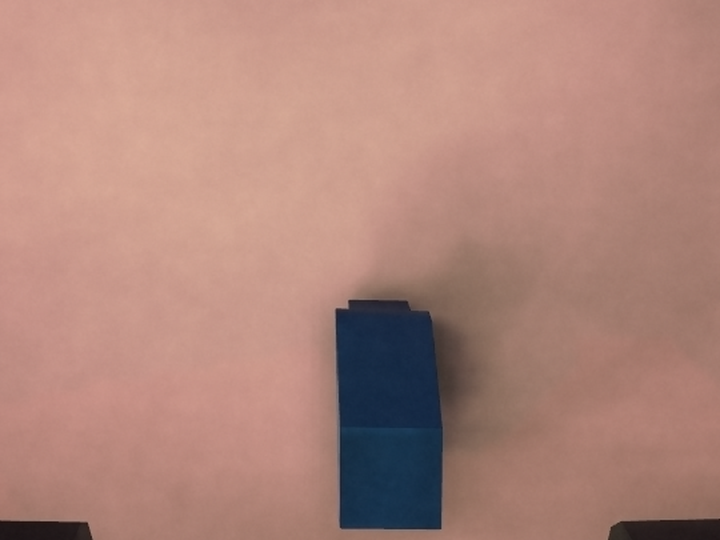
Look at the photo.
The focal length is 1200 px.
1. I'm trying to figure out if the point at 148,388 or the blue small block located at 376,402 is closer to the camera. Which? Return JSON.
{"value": "blue small block located at 376,402"}
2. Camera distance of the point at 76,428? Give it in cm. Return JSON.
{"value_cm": 13.0}
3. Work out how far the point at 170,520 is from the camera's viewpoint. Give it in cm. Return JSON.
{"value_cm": 13.3}
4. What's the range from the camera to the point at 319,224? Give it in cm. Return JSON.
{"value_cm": 12.5}
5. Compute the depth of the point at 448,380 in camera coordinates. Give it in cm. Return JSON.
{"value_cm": 12.9}
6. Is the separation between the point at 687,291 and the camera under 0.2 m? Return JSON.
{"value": true}
